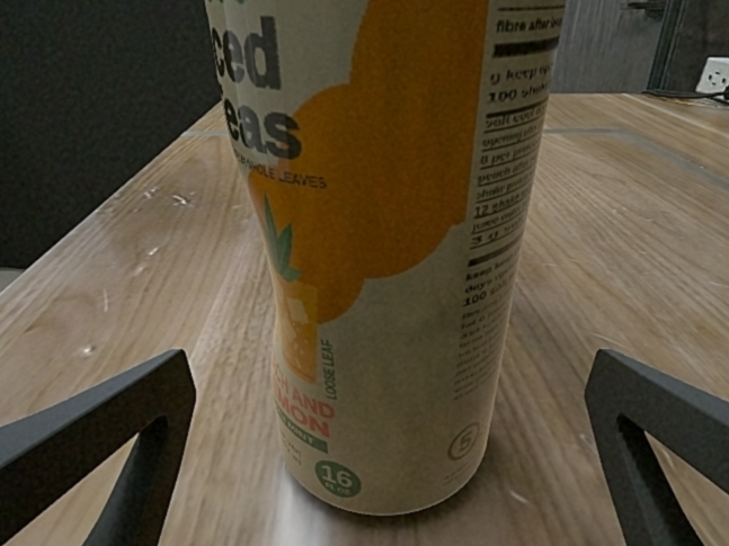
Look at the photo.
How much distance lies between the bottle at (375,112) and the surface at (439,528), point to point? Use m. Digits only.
0.111
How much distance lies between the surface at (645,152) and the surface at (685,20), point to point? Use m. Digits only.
0.526
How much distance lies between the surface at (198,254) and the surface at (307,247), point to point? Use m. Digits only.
0.209
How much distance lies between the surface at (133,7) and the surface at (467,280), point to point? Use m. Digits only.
1.939
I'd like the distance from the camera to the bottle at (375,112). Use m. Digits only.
0.076
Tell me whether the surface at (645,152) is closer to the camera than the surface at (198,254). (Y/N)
N
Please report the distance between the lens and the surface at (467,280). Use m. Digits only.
0.095
